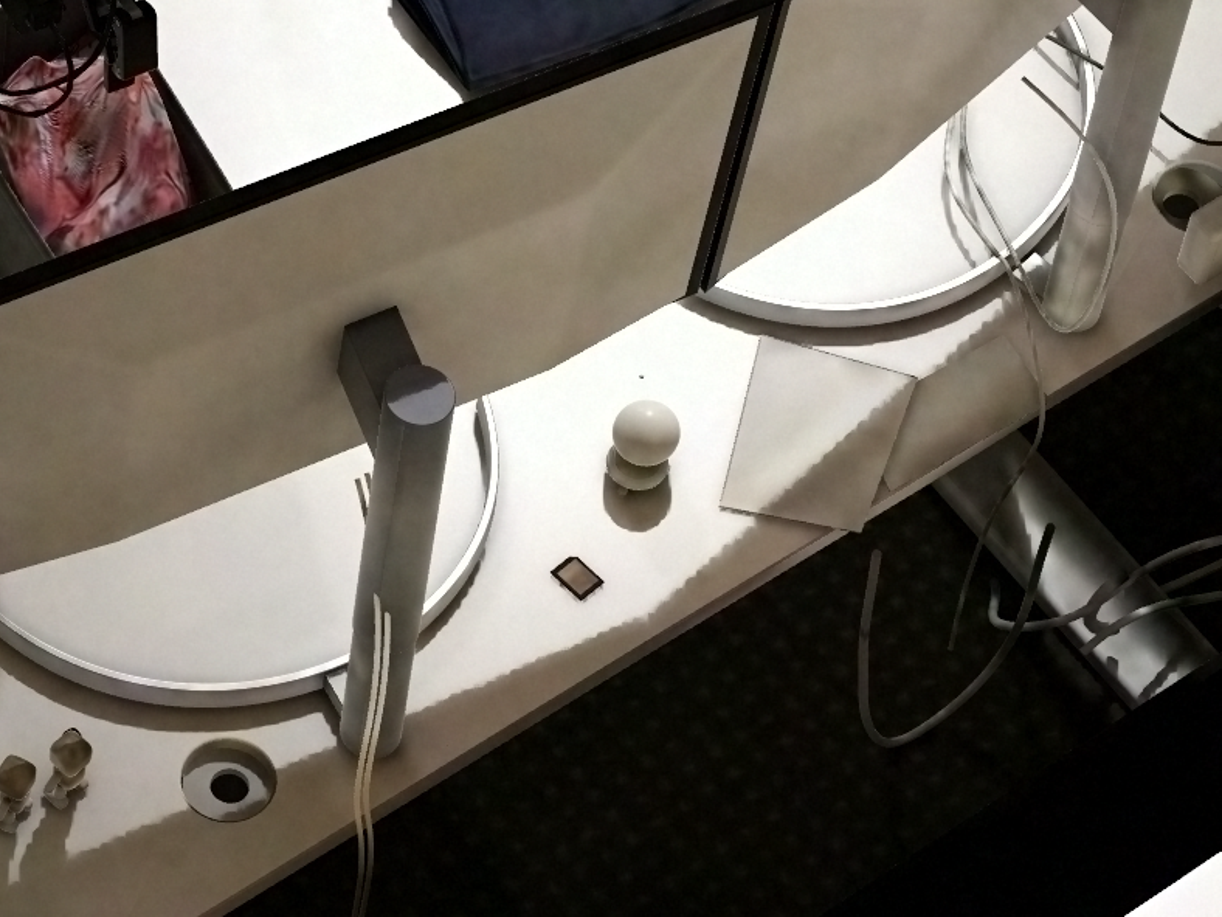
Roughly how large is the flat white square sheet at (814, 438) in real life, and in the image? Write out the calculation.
True size: about 11.2 cm
Endpoints: (739, 420), (888, 457)
Size in the image = sqrt((888 - 739)^2 + (457 - 420)^2) = 154 px
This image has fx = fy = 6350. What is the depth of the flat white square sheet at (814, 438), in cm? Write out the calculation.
Depth = focal length * true size / size in the image = 6350 * 11.2 / 154 = 461.8 cm
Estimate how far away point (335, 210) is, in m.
4.082
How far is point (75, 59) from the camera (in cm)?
465.9
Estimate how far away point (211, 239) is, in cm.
404.3
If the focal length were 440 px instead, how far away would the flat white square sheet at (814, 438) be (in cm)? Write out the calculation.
Depth = focal length * true size / size in the image = 440 * 11.2 / 154 = 32.0 cm
